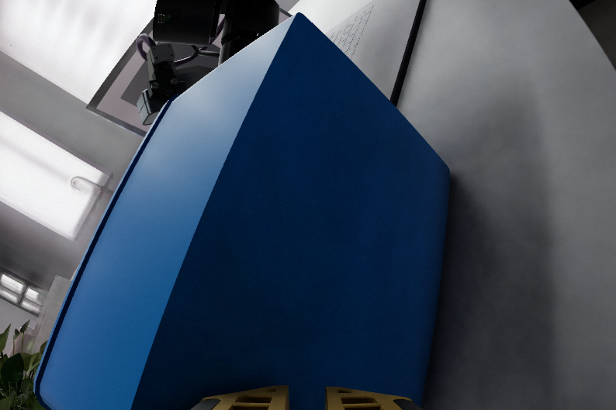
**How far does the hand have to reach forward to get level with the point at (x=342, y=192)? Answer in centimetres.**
6.3 cm from the fingertips.

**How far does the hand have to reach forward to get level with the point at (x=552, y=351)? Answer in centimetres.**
2.2 cm from the fingertips.

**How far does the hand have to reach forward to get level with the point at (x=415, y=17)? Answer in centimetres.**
33.3 cm from the fingertips.

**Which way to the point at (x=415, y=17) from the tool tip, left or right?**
The point at (x=415, y=17)? right.

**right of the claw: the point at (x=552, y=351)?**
yes

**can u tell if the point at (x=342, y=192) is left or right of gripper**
Right, judging by the image.

